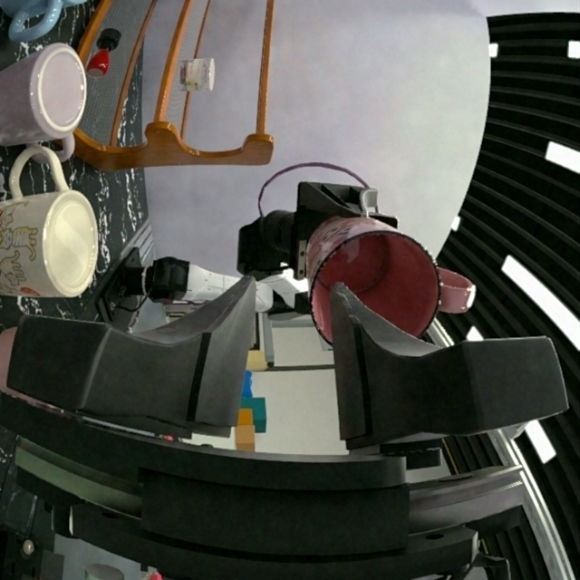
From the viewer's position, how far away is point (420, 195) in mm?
745

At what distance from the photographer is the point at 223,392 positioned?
0.091 m

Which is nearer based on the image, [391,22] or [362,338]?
[362,338]

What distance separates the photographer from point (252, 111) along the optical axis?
60.4cm

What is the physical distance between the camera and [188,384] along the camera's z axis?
0.066 metres

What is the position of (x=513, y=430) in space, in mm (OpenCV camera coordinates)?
(595, 373, 553)

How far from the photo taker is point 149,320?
764 mm

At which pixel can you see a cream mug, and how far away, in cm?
[44, 223], 17.3 cm

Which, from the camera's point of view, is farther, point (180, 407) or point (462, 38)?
point (462, 38)

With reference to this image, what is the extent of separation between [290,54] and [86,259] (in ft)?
2.064

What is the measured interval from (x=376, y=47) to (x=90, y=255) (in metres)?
0.750

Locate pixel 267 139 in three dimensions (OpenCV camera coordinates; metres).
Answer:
(-0.030, -0.206, 0.361)

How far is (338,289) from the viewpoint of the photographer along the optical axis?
0.436ft

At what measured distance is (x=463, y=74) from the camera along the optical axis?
0.542 meters

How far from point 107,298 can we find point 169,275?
12.9 cm

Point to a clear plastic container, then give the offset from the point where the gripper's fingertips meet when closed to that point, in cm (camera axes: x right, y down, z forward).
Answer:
[183,73], offset (-16.1, -31.7, 19.3)

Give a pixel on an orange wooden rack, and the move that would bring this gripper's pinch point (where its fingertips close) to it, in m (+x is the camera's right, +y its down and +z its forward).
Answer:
[101,96], offset (-0.309, -0.310, 0.193)

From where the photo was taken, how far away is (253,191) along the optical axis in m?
0.727

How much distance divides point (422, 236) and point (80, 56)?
940mm

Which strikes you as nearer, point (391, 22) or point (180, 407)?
point (180, 407)
